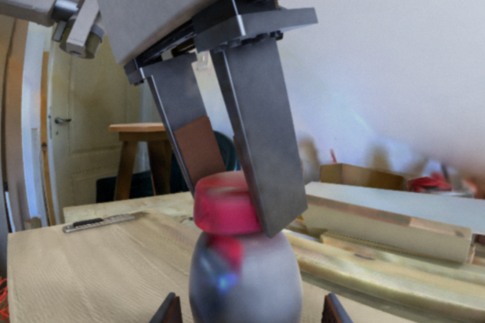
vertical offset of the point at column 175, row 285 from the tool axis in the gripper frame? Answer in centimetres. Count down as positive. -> 3.9
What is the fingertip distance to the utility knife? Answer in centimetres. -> 33.9
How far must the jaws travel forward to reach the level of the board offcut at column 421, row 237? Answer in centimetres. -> 12.4
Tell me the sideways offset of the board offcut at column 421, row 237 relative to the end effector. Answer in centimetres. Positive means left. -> -18.9
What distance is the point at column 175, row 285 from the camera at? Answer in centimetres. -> 26.1
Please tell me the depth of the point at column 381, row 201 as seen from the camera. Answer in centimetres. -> 45.8
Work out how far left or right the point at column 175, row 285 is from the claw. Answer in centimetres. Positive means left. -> 7.8
